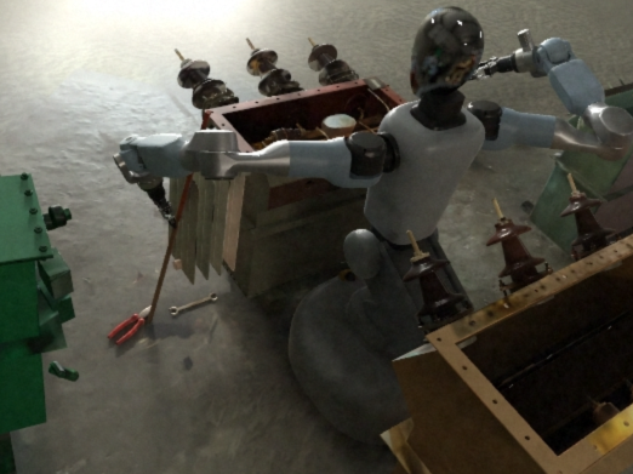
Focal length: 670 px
Of the brown transformer box near (x=626, y=354) and the brown rod near (x=165, y=267), the one sitting further away is the brown rod.
From the lens, point (x=324, y=312) is about 212 cm away.
Point (x=308, y=109) is more remote from the camera than point (x=406, y=433) by 65 cm.
Measured from the camera, the farther of point (x=398, y=404) and point (x=298, y=252) is point (x=298, y=252).
The 3D distance between point (x=308, y=109) and the brown transformer box near (x=626, y=354) comes to 128 cm.
Measured from the camera, point (x=431, y=34) is 153 cm away.
Along the camera's viewing axis, point (x=1, y=397) is 172 cm out.
